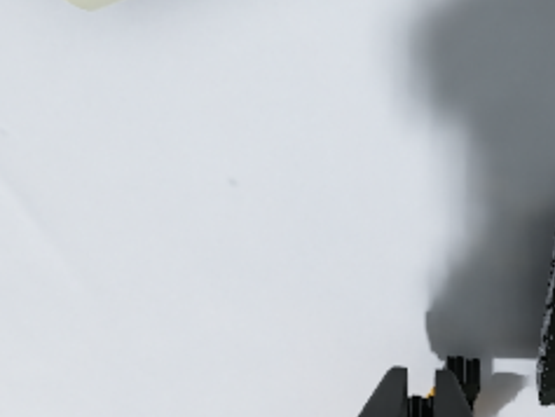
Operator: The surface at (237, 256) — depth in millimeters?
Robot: 112 millimeters
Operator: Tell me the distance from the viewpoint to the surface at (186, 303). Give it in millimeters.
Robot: 126 millimeters
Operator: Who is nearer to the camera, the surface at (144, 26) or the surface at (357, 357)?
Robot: the surface at (144, 26)
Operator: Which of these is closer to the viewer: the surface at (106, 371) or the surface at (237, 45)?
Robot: the surface at (237, 45)
